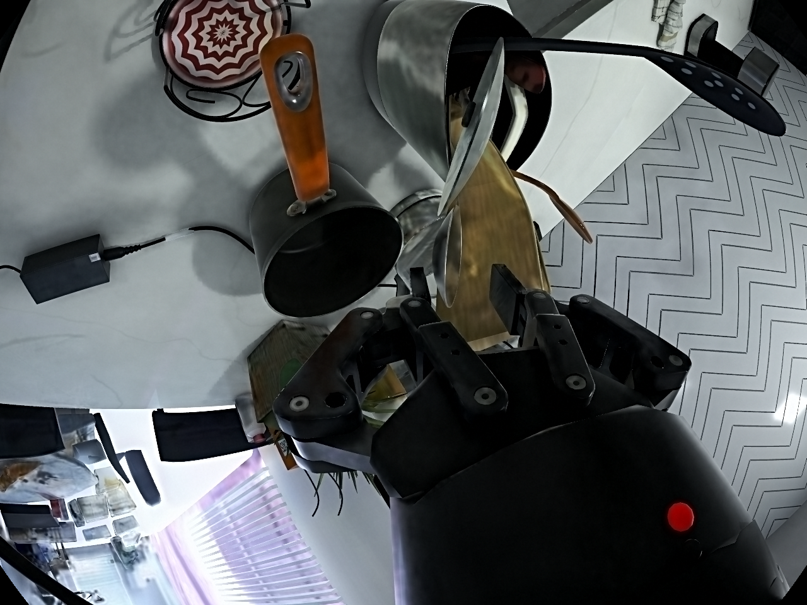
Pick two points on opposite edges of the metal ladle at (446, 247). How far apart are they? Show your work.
Physical size ≈ 5.8 cm
Opposite edges: (446, 216), (446, 306)
Size in the image = 306 − 216 = 90 px
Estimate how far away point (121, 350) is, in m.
0.384
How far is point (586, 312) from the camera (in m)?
0.119
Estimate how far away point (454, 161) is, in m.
0.169
